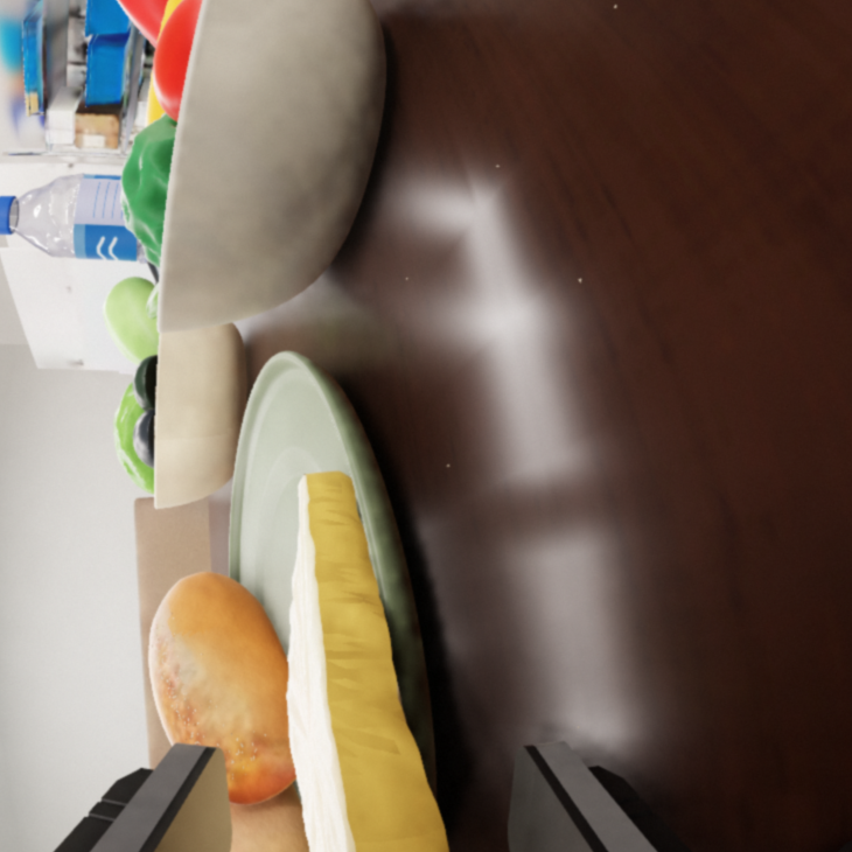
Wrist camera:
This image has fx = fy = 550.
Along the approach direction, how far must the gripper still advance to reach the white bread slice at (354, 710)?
0.010 m
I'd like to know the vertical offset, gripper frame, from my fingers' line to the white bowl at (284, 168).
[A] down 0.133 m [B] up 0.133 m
B
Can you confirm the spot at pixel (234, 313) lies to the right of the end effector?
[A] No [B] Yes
A
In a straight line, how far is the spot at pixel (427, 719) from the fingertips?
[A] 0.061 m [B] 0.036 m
B
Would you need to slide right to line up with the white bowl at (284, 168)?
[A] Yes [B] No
B
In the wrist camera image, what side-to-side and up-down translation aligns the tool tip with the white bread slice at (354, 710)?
left 0.003 m, up 0.014 m
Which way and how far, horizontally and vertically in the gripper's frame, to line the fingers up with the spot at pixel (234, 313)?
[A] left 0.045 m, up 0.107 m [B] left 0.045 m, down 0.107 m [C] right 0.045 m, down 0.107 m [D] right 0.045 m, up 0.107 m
A
